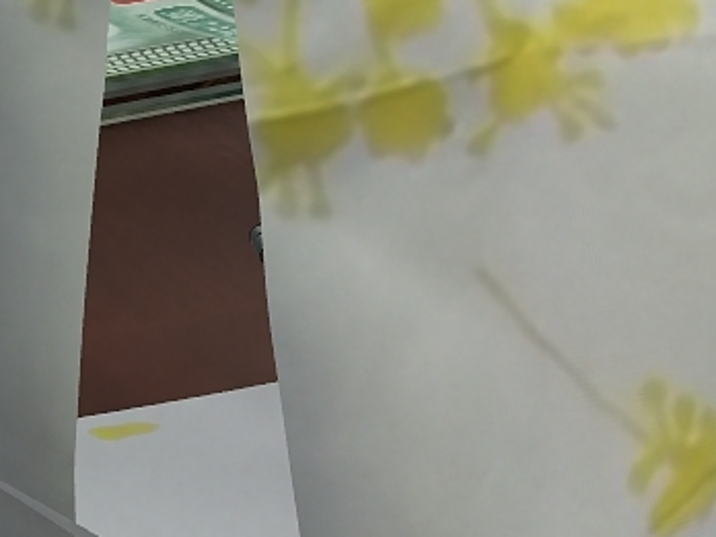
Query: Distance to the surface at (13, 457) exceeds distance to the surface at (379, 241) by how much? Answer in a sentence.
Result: Along the viewing axis, the surface at (13, 457) lies beyond the surface at (379, 241) by 0.177 m.
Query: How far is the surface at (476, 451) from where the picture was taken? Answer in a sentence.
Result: From where the picture was taken, the surface at (476, 451) is about 1.096 m away.
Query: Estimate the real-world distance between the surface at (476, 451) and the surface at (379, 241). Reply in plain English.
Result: Straight-line distance, the surface at (476, 451) to the surface at (379, 241): 0.068 m.
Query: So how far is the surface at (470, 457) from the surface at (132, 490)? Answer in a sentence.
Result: The real-world distance between the surface at (470, 457) and the surface at (132, 490) is approximately 0.294 m.
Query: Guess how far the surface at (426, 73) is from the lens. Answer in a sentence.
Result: From the viewpoint of this photo, the surface at (426, 73) is 1.109 m away.
